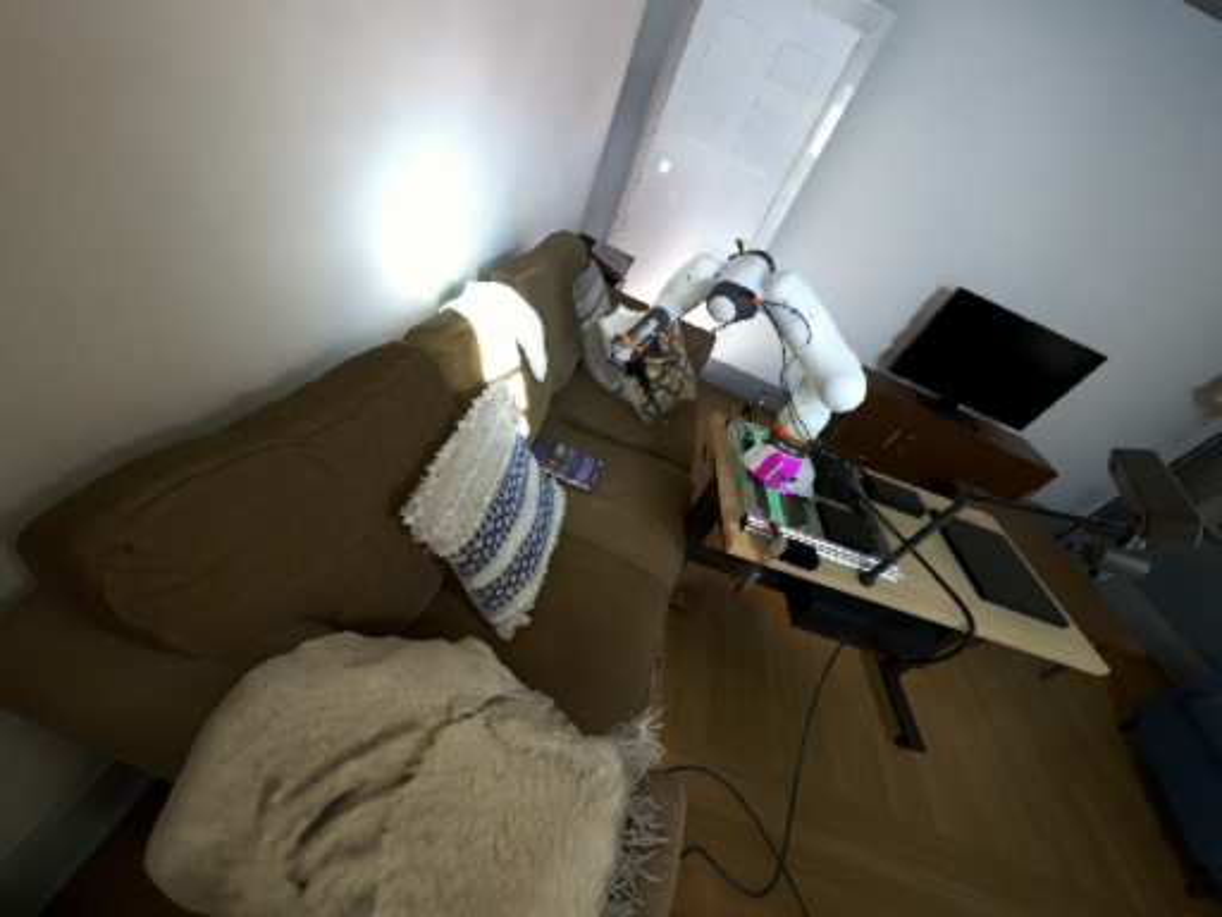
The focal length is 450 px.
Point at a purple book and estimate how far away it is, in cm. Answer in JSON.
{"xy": [581, 471], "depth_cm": 147.7}
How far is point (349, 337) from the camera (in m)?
1.064
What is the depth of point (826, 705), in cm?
172.7
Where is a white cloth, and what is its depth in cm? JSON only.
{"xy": [507, 304], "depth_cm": 128.4}
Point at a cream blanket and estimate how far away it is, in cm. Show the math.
Pixel: (533, 825)
Edge pixels: (179, 773), (646, 773)
Size in the image = 646 - 179 = 467 px
Physical size: about 54.4 cm
Distance from the camera = focal length * physical size / size in the image = 450 * 54.4 / 467 = 52.4 cm
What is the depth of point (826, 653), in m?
1.917
